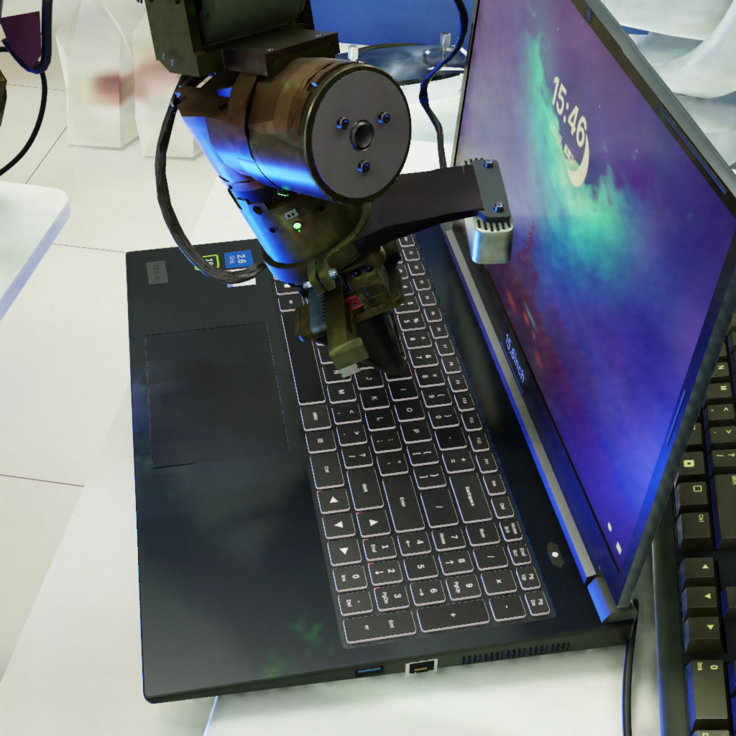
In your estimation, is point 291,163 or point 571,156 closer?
point 291,163

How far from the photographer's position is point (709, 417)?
2.210ft

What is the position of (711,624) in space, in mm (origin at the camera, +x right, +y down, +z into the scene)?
(165, 124, 563)

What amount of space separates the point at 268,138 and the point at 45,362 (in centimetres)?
154.2

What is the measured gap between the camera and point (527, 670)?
1.873ft

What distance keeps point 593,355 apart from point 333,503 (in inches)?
6.25

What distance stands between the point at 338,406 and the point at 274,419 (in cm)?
3.8

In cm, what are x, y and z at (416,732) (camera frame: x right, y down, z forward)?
(2.2, 16.9, 54.2)

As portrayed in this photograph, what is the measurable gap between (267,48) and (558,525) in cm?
28.2

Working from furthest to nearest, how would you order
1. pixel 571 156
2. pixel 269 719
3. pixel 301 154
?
pixel 571 156, pixel 269 719, pixel 301 154

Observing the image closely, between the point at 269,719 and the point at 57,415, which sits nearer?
the point at 269,719

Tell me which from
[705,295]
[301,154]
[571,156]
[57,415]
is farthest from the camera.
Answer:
[57,415]

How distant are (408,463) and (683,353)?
0.210 metres

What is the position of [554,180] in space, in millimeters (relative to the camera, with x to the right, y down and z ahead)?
(97, -97, 609)

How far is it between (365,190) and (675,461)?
0.178 metres

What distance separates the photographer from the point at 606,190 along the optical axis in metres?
0.544

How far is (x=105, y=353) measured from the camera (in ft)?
6.537

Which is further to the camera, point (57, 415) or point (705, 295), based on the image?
point (57, 415)

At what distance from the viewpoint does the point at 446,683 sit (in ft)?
1.849

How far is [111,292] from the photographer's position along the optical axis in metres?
2.123

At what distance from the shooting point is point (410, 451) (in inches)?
25.67

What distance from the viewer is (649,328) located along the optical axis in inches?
19.89

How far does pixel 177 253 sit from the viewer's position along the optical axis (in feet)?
2.620
